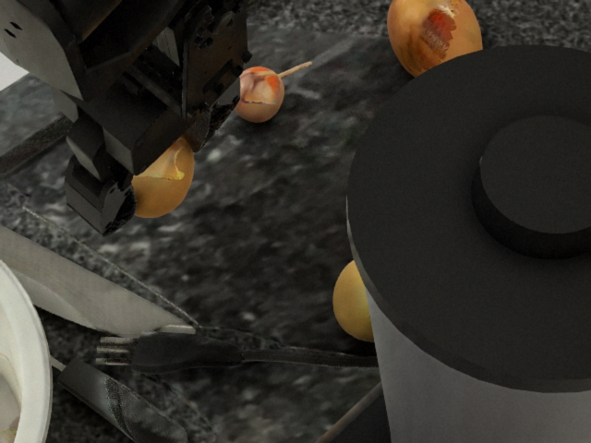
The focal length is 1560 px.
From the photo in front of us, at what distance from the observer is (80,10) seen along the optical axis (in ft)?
1.75

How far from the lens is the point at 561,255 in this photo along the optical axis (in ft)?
1.73

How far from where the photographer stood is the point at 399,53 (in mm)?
1004

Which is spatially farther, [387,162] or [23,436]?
[23,436]

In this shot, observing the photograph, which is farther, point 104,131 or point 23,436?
point 23,436

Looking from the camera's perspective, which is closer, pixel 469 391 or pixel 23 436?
pixel 469 391

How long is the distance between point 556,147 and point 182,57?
18.4 centimetres

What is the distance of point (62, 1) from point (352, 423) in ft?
0.94

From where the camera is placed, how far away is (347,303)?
89.2cm

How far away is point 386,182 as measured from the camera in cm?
54.8

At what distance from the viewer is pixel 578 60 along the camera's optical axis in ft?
1.89

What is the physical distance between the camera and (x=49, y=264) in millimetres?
937

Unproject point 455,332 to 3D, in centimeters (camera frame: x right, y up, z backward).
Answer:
(5.3, -3.7, -51.7)

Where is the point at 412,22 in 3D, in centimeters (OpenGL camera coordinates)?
(7.4, 12.6, -99.1)

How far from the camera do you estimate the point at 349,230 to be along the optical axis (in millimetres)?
543

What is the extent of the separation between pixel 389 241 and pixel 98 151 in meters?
0.25

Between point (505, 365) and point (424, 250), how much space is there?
0.162 feet
